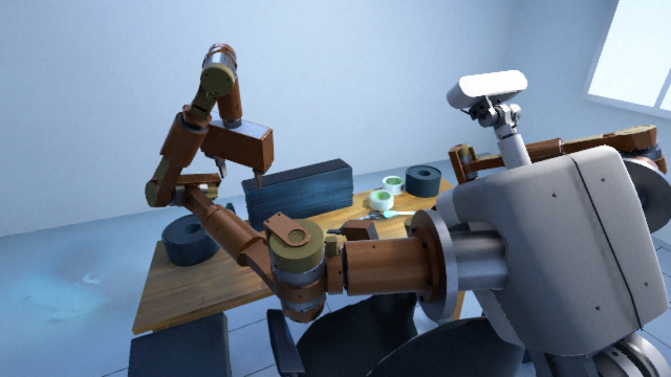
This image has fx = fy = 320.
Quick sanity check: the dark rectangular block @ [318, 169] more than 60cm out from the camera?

yes

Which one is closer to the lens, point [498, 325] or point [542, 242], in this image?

point [542, 242]

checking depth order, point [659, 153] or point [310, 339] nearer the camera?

point [659, 153]

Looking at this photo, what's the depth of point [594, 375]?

about 45.5cm

